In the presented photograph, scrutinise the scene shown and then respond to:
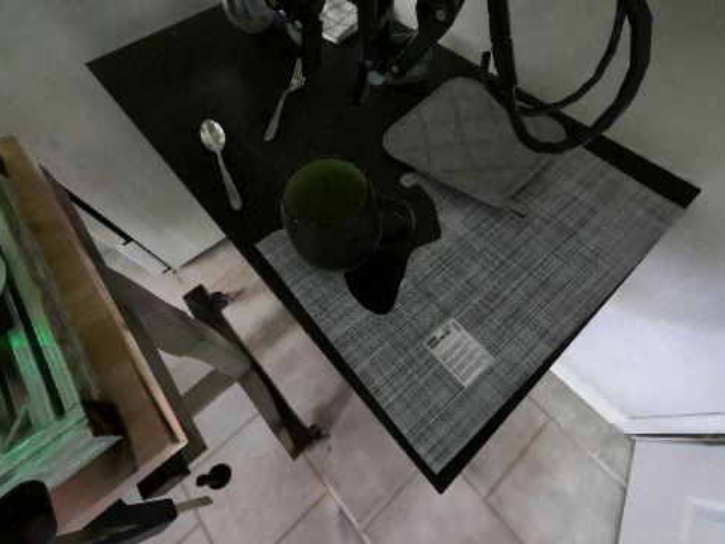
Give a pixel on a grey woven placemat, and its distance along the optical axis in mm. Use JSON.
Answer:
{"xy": [431, 377], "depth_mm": 333}

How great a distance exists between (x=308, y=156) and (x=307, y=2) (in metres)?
0.285

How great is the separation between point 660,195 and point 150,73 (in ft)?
2.749

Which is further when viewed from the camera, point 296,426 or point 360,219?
point 296,426

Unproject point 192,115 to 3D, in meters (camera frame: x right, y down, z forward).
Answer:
(-0.274, -0.254, 0.552)

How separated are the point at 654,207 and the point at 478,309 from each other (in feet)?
0.907

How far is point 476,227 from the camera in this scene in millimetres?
408

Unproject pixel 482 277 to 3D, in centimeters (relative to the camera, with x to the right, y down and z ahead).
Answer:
(14.3, 0.7, 37.7)

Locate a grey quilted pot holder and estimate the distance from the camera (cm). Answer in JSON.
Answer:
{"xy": [470, 139], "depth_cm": 45.7}

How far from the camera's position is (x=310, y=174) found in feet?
1.160

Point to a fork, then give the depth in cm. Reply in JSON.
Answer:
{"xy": [275, 118], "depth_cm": 51.9}

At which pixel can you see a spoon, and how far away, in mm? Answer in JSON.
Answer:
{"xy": [216, 139], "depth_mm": 518}

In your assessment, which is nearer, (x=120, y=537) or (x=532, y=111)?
(x=532, y=111)

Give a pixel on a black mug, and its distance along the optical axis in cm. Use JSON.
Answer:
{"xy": [348, 209], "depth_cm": 41.0}

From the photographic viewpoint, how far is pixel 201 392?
97.4 centimetres

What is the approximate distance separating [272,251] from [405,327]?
0.625 feet

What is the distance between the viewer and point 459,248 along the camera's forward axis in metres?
0.398

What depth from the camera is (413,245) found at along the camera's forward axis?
40.6 cm

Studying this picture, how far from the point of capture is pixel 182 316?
718 mm

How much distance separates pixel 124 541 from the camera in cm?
36.7

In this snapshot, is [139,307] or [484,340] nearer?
[484,340]

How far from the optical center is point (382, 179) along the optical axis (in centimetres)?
45.8
